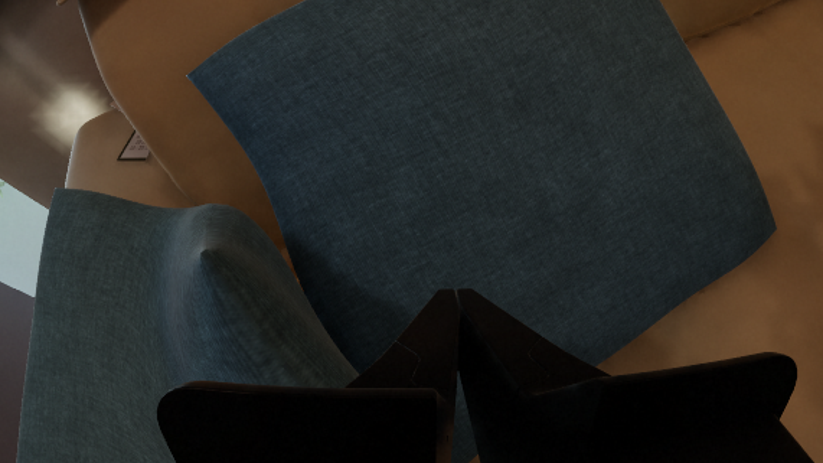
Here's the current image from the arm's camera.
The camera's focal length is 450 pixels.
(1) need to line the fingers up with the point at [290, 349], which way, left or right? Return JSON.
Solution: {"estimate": "left"}
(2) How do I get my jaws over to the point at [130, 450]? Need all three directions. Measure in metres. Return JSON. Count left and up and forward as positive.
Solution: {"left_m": 0.195, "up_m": -0.148, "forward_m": 0.063}
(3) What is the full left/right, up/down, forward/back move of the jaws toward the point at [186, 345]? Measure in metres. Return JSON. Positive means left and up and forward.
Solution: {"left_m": 0.119, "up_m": -0.056, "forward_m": 0.060}
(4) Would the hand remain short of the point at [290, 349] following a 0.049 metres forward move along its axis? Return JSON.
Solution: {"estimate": false}
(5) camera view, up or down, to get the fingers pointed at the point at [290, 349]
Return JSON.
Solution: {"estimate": "down"}
